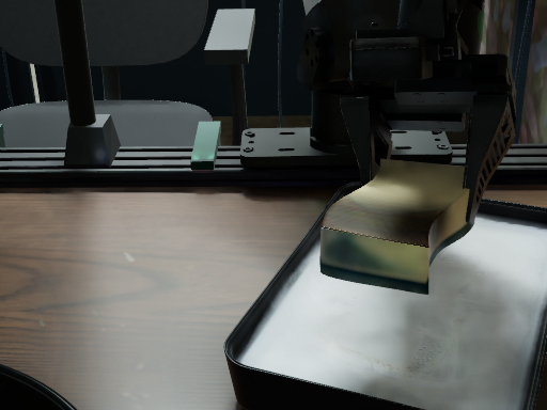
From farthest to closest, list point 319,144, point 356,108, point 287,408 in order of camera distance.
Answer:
point 319,144 → point 356,108 → point 287,408

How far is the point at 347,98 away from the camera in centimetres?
54.5

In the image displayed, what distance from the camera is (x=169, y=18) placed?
5.539 ft

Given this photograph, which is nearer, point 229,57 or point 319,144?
point 319,144

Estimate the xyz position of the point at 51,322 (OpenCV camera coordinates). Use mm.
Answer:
(-162, 86, 616)

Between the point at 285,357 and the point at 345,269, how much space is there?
0.078m

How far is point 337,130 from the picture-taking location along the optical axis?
77.8 centimetres

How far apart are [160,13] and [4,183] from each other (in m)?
0.944

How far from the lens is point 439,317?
22.33 inches

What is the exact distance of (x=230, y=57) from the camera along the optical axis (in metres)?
1.369

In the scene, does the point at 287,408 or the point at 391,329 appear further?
the point at 391,329

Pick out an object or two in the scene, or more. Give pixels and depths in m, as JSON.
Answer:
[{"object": "tan sponge", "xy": [417, 209], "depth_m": 0.499}]

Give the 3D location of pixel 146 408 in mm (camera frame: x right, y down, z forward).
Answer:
(-80, 128, 531)

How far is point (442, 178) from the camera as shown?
0.535 metres

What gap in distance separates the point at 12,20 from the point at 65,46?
3.282ft

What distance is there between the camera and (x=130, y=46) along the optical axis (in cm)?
170.8

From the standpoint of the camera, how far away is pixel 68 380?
55.7 cm

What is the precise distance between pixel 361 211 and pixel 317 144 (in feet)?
0.975
